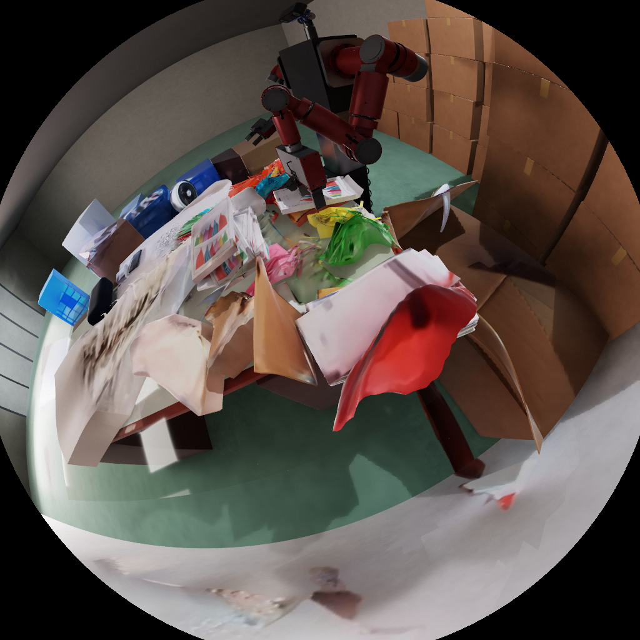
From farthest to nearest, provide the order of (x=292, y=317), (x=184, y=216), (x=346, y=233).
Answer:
(x=184, y=216), (x=346, y=233), (x=292, y=317)

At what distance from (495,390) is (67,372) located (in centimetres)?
185.6

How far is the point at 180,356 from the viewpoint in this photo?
1.668 ft

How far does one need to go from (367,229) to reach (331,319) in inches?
11.92

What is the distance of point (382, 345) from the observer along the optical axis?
0.337 m

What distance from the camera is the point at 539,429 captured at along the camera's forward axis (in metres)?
0.496

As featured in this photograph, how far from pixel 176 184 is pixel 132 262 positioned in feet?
2.835

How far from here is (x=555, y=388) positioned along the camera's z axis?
53.0 centimetres

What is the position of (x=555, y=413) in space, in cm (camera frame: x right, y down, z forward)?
(86.0, 34.1, 49.2)

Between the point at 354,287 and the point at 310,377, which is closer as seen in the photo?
the point at 310,377

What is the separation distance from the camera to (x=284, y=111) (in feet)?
1.108

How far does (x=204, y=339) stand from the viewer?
0.560 m

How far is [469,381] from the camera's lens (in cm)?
84.8

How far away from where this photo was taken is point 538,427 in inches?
19.70

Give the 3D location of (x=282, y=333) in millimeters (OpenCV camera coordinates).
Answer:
(-67, 24, 410)

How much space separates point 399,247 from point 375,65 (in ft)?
1.723

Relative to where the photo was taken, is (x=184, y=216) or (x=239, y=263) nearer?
(x=239, y=263)
